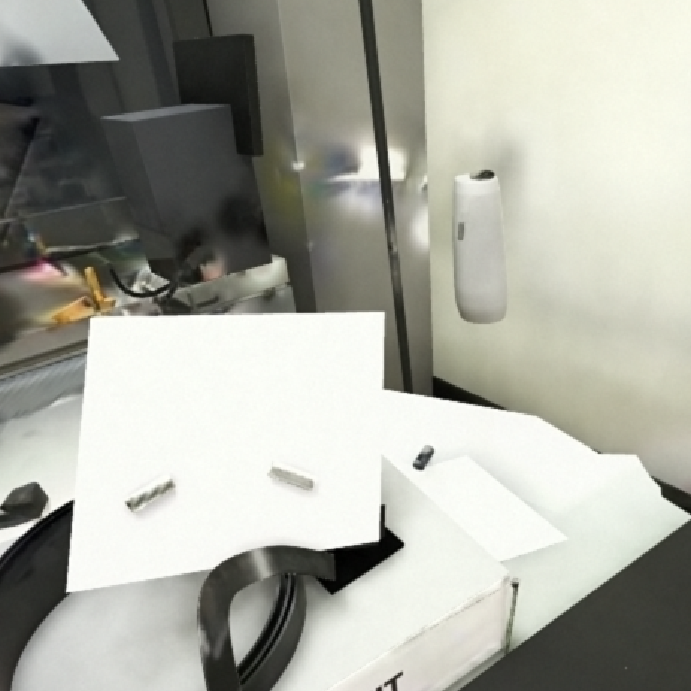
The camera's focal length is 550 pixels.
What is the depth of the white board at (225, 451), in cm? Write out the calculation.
Physical size ≈ 22.9 cm
Endpoints: (79, 454), (380, 449)
Size in pixels = √((380 − 79)² + (454 − 449)²) = 301 px
Depth = focal length × physical size / size in pixels = 550 × 22.9 / 301 = 41.8 cm
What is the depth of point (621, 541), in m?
0.65
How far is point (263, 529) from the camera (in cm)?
43.5
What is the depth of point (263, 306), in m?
1.43
